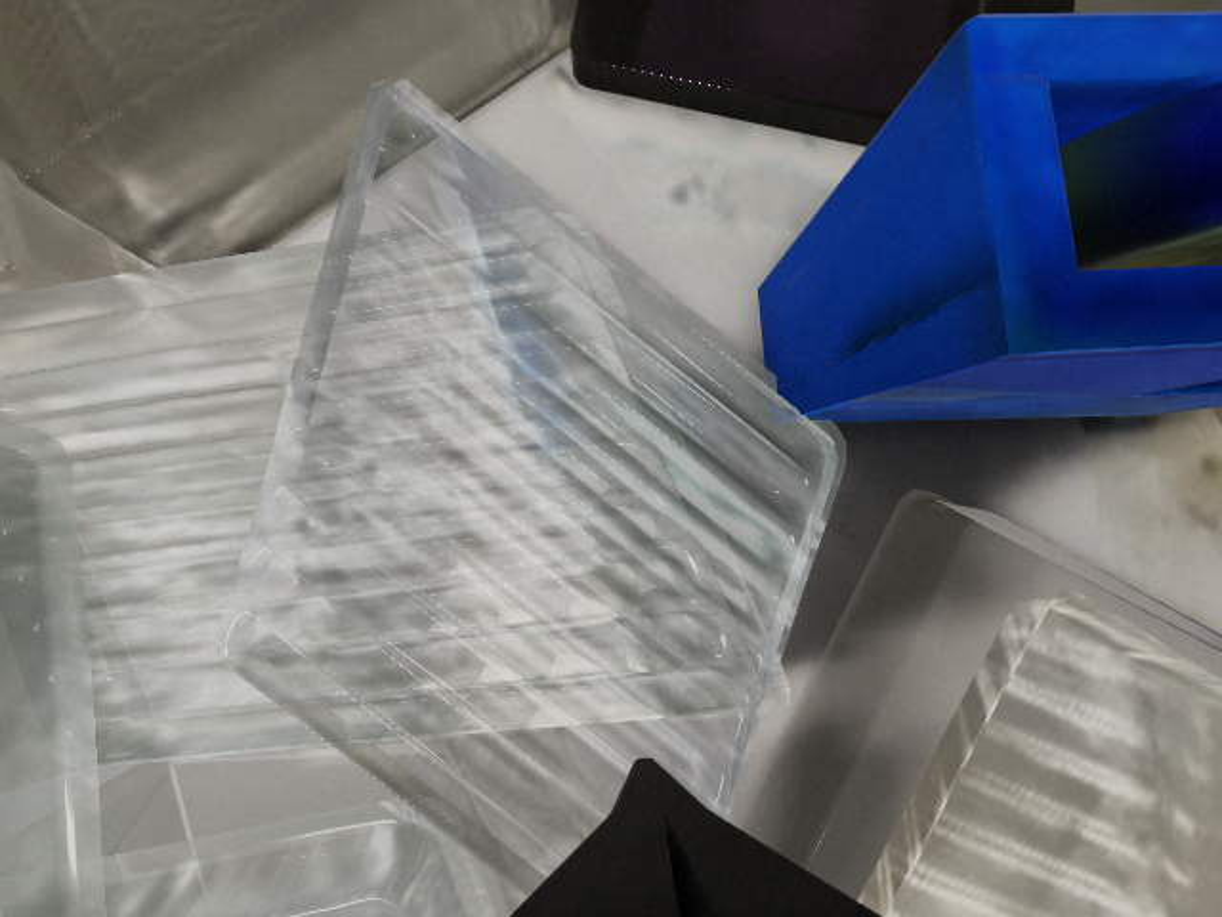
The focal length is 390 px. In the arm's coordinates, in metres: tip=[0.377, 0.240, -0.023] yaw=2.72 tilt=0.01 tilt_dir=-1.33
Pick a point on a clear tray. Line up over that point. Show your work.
Clear tray: at (426, 329)
Where the gripper would land: (640, 749)
Offset right in the image ≈ -0.058 m
Offset up in the image ≈ 0.111 m
Image right, in the arm's axes = (cos(yaw), sin(yaw)) = (cos(2.72), sin(2.72)) = (-0.912, 0.409)
Image up, in the arm's axes = (-sin(yaw), cos(yaw)) = (-0.409, -0.912)
Move = offset right * image right + offset up * image up = -0.058 * (-0.912, 0.409) + 0.111 * (-0.409, -0.912) = (0.007, -0.125) m
Target = tip + move = (0.377, 0.240) + (0.007, -0.125) = (0.384, 0.115) m
Length of the move = sqrt(0.007^2 + (-0.125)^2) = 0.125 m
Lined up before moving (within 0.02 m)? 0.125 >= 0.02, so no
